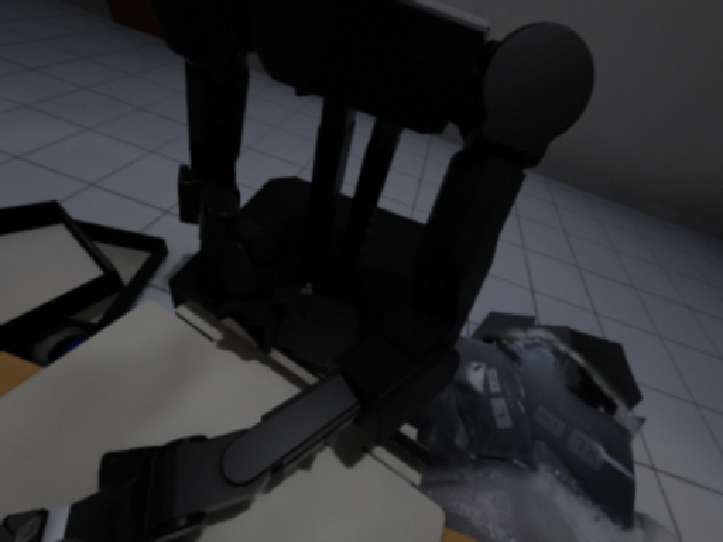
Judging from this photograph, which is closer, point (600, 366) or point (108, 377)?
point (108, 377)

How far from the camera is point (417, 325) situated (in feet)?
1.404

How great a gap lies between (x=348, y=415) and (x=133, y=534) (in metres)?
0.217

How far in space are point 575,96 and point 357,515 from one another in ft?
1.949

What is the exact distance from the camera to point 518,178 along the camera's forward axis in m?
0.366

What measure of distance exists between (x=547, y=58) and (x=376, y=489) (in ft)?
1.954

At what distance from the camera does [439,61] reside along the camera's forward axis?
317 mm

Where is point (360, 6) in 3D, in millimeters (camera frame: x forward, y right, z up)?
(303, -1, 274)

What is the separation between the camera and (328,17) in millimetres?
316

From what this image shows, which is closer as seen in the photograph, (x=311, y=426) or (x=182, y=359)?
(x=311, y=426)

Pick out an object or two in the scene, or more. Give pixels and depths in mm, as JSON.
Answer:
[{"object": "grey bag", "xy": [485, 387], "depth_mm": 802}]

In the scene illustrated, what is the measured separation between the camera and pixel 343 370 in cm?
36.5

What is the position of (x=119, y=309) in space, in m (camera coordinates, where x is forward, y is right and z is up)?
(0.769, -0.638, -0.102)

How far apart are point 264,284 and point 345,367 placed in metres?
0.176

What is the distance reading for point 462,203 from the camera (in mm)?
361

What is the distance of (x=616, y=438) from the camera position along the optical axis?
869 millimetres

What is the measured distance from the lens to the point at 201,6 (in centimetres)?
33.4

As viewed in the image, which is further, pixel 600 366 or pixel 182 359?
pixel 600 366
